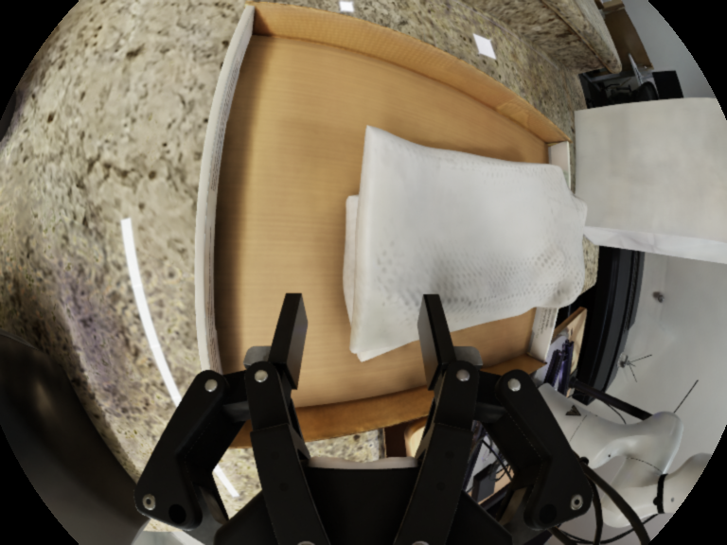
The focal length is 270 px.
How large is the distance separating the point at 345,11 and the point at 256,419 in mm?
307

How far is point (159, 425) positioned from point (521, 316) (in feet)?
1.42

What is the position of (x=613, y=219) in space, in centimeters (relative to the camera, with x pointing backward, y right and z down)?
(-29.0, 39.1, -8.4)

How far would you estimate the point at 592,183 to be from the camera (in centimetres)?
32.5

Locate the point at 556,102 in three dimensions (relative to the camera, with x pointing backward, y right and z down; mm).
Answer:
(-313, 325, -287)

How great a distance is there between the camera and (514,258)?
0.23m

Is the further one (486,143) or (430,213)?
(486,143)

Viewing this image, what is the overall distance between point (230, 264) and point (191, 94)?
0.14 meters

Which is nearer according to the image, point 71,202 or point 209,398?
point 209,398

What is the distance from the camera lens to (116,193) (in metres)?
0.13

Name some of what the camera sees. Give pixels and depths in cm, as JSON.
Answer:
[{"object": "white towel", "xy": [408, 241], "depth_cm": 16.5}]

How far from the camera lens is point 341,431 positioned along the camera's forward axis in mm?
195

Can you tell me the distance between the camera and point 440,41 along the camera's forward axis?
213 millimetres

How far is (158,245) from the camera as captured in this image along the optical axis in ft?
0.51

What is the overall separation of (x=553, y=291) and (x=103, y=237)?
42.2 cm

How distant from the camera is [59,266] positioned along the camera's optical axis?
0.381 feet

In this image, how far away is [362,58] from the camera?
18.5cm

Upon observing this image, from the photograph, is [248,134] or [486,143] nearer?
[248,134]
